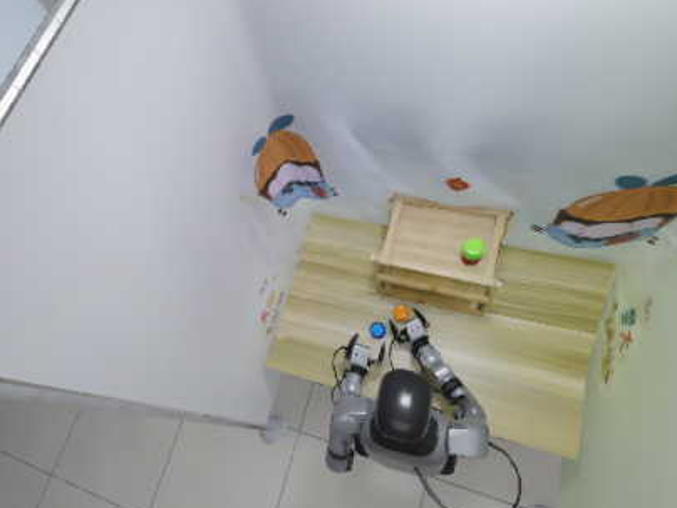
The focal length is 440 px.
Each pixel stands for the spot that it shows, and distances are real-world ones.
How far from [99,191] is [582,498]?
1503 mm

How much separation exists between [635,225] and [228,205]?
1011 mm

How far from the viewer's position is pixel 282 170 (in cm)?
132.8

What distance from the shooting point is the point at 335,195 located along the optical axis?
1448 mm

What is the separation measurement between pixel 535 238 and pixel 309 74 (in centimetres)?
87.9

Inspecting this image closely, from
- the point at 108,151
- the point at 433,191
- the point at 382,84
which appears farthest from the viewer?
the point at 433,191

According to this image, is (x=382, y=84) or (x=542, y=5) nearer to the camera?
(x=542, y=5)

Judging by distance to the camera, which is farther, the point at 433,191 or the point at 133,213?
the point at 433,191

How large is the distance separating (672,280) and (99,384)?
128.8cm

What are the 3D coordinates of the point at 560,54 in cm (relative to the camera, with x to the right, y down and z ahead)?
(37.7, -34.5, 82.2)

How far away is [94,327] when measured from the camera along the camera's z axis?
2.290 ft

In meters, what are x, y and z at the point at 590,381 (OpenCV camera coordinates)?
(0.786, 0.407, 1.492)

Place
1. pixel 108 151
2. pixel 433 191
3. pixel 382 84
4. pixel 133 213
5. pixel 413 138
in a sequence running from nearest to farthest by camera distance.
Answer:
pixel 108 151, pixel 133 213, pixel 382 84, pixel 413 138, pixel 433 191

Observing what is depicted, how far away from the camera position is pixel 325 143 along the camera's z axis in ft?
3.975

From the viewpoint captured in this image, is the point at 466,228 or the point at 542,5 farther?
the point at 466,228

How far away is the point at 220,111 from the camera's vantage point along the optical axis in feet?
3.109

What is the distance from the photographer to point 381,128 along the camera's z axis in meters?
1.106

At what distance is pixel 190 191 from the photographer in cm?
89.7

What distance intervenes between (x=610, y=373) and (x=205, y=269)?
118.4cm

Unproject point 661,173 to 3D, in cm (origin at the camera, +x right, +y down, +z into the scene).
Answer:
(66.1, -16.6, 100.5)

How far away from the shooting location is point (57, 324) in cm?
62.1

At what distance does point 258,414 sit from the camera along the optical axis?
161.7cm

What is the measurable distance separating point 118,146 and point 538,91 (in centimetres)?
77.7
